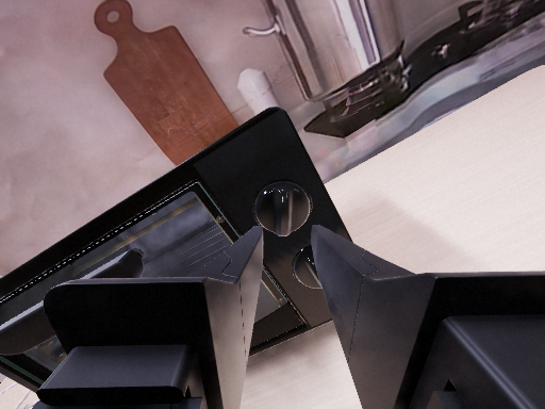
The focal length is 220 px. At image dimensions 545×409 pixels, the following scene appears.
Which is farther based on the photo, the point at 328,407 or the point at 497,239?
the point at 497,239

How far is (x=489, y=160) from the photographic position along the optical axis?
27.7cm

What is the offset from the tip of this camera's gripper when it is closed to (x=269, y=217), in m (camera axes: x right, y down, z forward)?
(-0.009, -0.007, 0.028)

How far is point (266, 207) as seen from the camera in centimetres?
13.8

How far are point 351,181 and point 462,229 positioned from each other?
0.218 meters

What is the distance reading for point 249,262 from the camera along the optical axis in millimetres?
73

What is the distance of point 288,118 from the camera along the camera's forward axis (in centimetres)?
12.6

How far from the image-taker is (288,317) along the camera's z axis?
0.185 m

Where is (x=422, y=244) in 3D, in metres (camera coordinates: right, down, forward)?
(0.156, 0.042, 0.228)

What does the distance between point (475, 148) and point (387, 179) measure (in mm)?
115

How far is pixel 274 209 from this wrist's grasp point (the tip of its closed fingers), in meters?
0.029

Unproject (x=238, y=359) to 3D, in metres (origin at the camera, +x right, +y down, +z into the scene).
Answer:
(-0.010, 0.045, 0.063)

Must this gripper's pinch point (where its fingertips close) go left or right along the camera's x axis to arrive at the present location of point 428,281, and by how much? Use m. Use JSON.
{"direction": "right", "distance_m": 0.020}

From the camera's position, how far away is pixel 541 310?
0.040 metres

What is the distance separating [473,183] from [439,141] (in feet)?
0.498

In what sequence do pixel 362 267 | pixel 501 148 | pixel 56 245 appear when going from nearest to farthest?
pixel 362 267, pixel 56 245, pixel 501 148

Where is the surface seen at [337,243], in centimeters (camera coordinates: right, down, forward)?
(2.5, 1.5, 8.4)

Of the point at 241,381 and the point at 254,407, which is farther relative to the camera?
the point at 254,407

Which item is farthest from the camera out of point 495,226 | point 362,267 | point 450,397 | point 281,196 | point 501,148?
point 501,148

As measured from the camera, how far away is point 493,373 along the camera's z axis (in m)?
0.032

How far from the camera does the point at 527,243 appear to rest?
17.8cm

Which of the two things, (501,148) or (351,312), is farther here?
(501,148)

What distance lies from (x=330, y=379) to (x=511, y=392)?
0.598ft

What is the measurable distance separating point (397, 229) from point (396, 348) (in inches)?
9.70

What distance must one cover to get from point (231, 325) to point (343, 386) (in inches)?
6.53

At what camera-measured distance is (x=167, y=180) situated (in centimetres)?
13.6

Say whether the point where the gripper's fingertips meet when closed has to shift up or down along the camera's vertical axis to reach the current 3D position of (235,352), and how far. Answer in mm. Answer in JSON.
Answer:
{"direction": "down", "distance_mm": 24}
